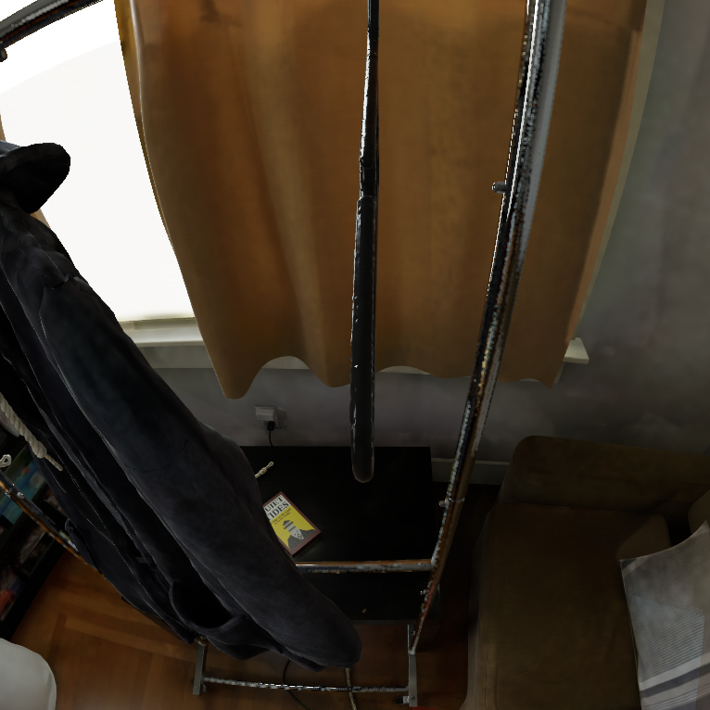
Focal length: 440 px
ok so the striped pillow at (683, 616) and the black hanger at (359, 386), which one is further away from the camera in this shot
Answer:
In terms of distance to the camera, between the striped pillow at (683, 616) and the black hanger at (359, 386) the larger belongs to the striped pillow.
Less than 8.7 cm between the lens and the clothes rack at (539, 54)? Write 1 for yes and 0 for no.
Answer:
0
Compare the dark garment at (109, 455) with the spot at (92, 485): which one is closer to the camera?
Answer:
Between the dark garment at (109, 455) and the spot at (92, 485), the one more in the foreground is the dark garment at (109, 455).
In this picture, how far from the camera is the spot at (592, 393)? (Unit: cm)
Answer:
In this image, the depth of the spot at (592, 393) is roughly 135.7 cm.
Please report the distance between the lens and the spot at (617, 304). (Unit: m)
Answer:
The camera is separated from the spot at (617, 304) by 1.123 m.
